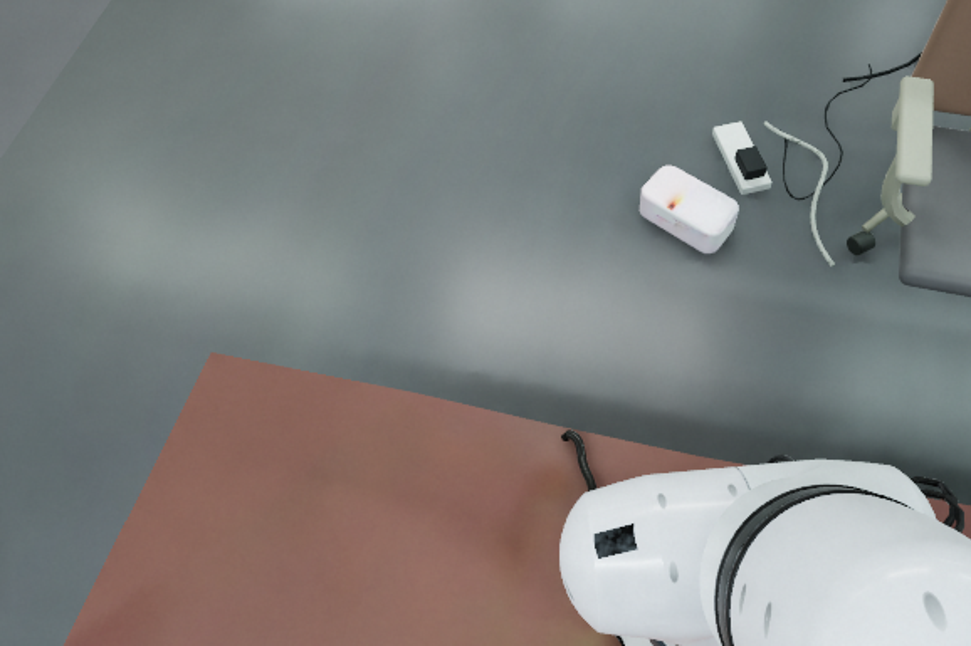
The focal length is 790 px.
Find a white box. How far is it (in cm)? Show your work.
Position in the image: (716, 217)
Edge pixels: (645, 183), (729, 233)
Span in pixels = sqrt((729 - 645)**2 + (233 - 183)**2) = 98 px
Physical span ~ 23.7 cm
Depth = focal length * physical span / span in pixels = 790 * 23.7 / 98 = 191.1 cm
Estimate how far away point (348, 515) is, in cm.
93.0
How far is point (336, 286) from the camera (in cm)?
195.6
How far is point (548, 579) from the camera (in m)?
0.883
